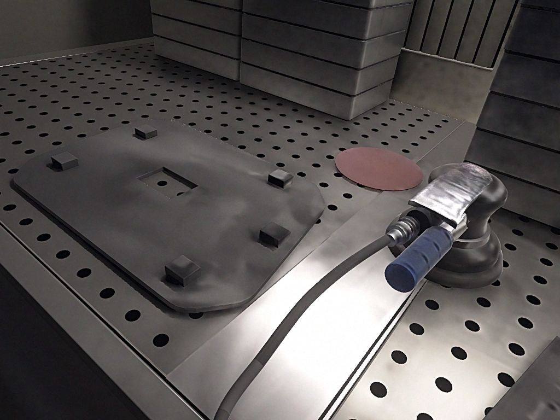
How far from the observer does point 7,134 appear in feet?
1.808

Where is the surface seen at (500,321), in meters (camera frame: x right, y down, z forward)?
(0.189, 0.095, 0.344)

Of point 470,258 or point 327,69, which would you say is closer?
point 470,258

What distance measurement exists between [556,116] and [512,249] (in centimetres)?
14.6

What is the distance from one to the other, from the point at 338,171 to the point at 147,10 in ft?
2.538

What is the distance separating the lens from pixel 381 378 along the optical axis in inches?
11.47

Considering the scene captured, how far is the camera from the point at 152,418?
254 millimetres

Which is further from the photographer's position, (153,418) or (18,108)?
(18,108)

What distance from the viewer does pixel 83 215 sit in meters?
0.407

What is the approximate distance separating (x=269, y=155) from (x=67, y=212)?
0.867 ft

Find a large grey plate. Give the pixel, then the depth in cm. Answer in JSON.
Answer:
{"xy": [241, 235], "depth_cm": 40.1}

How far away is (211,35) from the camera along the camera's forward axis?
792mm

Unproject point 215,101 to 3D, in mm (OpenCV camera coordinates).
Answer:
(-114, -192, 708)

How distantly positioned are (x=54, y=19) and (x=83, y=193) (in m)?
0.626

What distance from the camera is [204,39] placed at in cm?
80.6

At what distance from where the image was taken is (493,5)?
0.659 meters

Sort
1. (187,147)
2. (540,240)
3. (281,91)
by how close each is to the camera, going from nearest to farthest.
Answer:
(540,240) < (187,147) < (281,91)

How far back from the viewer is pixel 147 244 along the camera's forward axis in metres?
0.379
